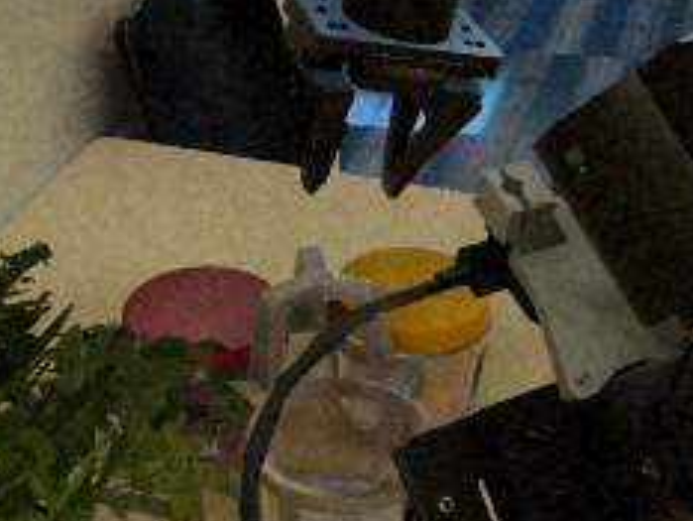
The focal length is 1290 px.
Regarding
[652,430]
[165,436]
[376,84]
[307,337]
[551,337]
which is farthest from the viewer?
[307,337]

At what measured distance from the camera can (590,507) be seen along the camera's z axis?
39.7cm

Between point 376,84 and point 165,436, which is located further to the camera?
point 376,84

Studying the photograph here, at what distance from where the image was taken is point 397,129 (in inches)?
27.89

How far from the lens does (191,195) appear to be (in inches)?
40.04

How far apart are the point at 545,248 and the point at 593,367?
0.142 feet

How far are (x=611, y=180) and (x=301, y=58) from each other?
0.335 metres

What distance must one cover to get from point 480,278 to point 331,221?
56.9cm

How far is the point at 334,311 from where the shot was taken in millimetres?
737

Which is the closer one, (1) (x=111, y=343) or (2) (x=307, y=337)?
(1) (x=111, y=343)

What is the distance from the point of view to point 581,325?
1.329 ft

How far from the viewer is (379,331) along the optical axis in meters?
0.681

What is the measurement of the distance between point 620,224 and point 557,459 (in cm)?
10.1

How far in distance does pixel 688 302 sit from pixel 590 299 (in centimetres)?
9.0

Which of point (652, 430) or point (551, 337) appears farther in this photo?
point (551, 337)

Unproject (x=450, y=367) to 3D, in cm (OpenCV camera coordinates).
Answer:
(5.8, 6.0, 72.0)

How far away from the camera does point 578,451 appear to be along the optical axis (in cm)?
40.0

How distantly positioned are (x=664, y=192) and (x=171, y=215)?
0.704 metres

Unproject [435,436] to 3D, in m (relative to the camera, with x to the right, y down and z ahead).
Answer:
(0.029, 0.056, 0.410)

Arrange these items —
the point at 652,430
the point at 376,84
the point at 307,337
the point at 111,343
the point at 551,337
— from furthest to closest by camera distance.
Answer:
the point at 307,337
the point at 376,84
the point at 111,343
the point at 551,337
the point at 652,430

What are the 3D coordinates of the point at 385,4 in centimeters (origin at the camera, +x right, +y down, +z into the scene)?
(1.9, -12.5, 62.7)

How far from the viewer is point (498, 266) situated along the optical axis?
16.78 inches

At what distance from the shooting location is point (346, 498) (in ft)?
2.022
